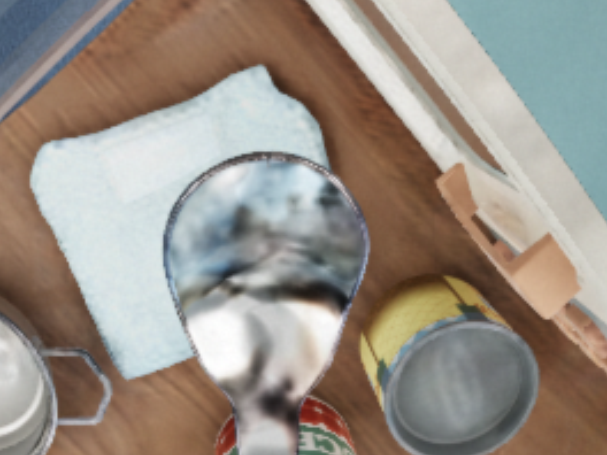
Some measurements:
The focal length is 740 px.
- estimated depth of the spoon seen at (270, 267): 4.7 inches
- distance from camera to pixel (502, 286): 13.5 inches
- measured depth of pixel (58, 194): 11.6 inches
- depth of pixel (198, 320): 4.6 inches
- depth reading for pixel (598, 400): 14.6 inches
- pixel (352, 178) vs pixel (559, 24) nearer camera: pixel (559, 24)
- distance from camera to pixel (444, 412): 11.9 inches
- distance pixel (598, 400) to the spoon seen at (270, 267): 12.3 inches
